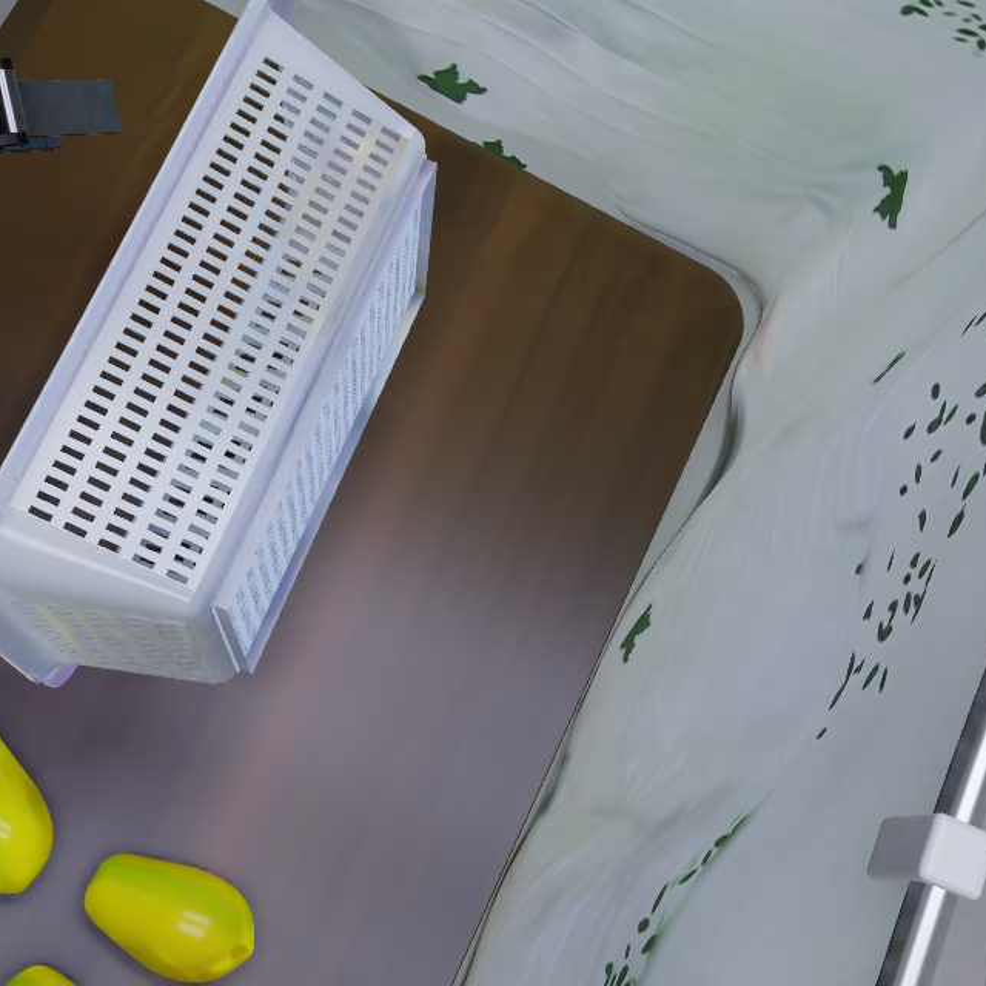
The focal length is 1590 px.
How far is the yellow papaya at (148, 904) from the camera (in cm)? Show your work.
Physical size ≈ 11.1 cm
Edges: (92, 877), (249, 955)
Size in pixels = √((249 - 92)² + (955 - 877)²) = 175 px
Distance = focal length · physical size / size in pixels = 1590 · 11.1 / 175 = 100.9 cm
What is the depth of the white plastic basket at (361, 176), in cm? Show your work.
Physical size ≈ 34.7 cm
Edges: (69, 677), (378, 97)
Size in pixels = √((378 - 69)² + (677 - 97)²) = 657 px
Distance = focal length · physical size / size in pixels = 1590 · 34.7 / 657 = 84.0 cm
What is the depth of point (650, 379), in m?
1.245
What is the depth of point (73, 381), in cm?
70.1
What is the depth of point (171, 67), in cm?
119.9
